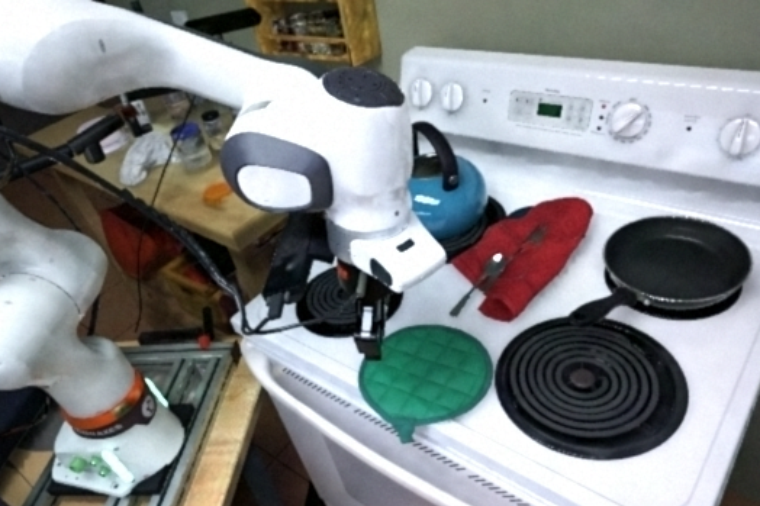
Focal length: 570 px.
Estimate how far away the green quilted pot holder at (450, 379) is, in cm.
85.7
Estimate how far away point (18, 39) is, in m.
0.462
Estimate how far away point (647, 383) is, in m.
0.744
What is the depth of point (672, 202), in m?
0.990
